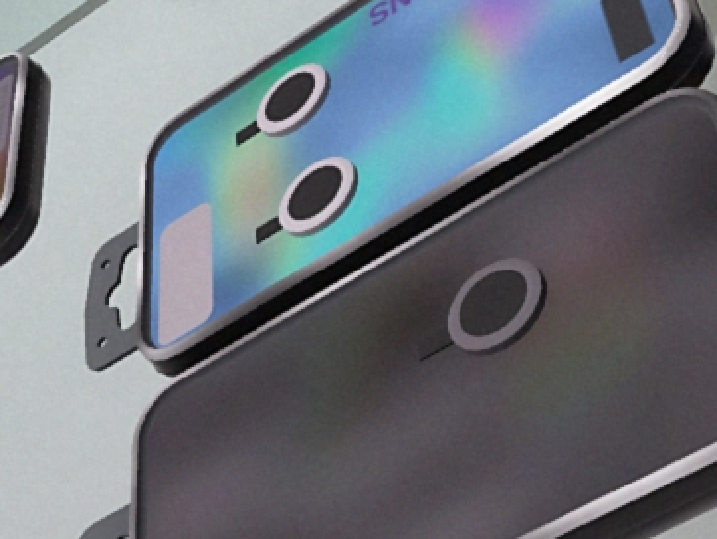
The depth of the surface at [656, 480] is 16.4cm.
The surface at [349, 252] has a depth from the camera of 22.0cm.
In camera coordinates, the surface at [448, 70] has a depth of 23.2cm.
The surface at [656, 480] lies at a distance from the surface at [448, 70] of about 8.6cm.
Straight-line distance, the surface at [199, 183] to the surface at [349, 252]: 4.4cm.
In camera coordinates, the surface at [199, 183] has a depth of 25.6cm.
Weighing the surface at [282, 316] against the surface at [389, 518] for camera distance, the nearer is the surface at [389, 518].
